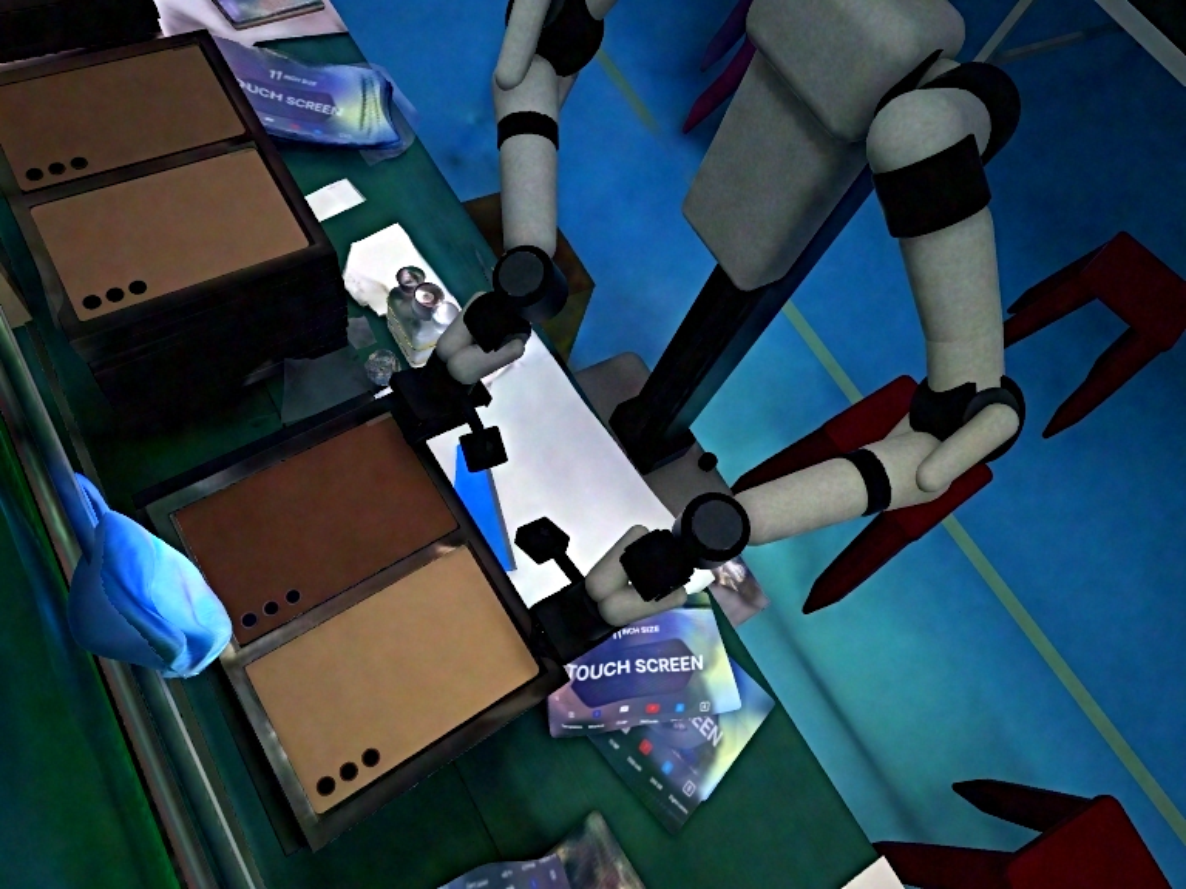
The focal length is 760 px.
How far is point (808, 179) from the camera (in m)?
0.877
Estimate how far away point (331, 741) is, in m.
0.768
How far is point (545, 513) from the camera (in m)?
1.049
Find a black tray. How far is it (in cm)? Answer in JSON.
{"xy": [555, 679], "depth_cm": 82.9}
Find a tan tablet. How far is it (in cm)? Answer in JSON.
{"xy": [383, 682], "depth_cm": 79.9}
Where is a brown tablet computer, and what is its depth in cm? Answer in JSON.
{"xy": [379, 511], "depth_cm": 87.1}
